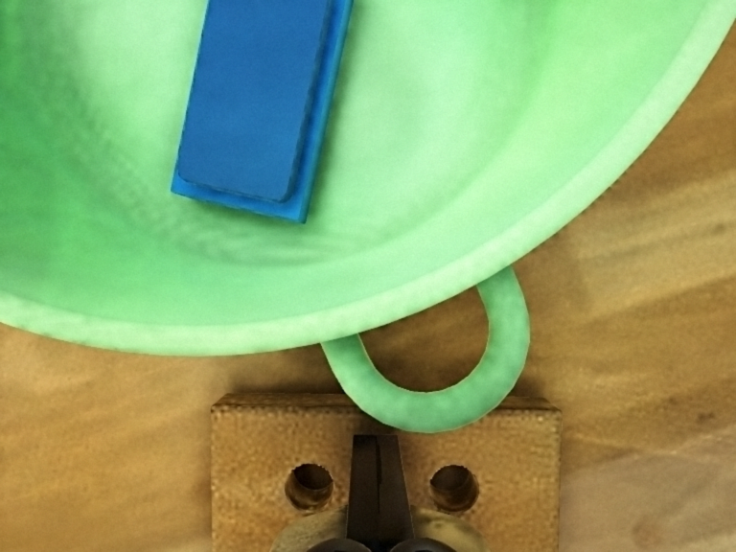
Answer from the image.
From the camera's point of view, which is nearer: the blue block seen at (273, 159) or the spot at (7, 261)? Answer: The spot at (7, 261) is nearer.
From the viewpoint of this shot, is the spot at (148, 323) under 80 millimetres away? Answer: yep
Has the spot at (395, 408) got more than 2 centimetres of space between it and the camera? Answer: yep
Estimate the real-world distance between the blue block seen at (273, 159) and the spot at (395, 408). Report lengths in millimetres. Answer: Roughly 60 millimetres in a straight line.
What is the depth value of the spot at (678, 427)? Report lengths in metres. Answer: Depth: 0.105 metres.
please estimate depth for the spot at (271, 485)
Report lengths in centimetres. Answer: Somewhere near 9.8 centimetres.
